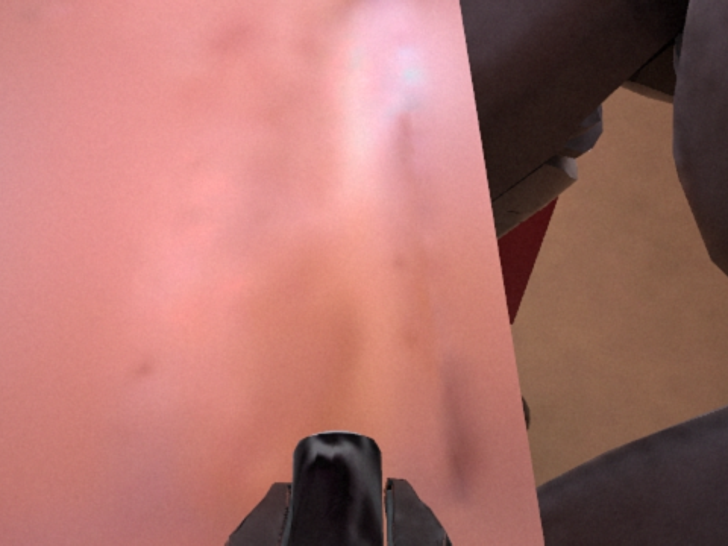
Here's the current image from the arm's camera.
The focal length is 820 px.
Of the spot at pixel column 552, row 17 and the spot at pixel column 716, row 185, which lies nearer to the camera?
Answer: the spot at pixel column 716, row 185
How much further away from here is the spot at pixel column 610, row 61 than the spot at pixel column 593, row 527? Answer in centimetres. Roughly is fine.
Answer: 7 cm
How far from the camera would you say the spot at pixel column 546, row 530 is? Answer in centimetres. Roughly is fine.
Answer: 26 cm
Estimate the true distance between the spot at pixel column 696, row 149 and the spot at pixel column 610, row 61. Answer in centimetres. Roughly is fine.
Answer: 7 cm
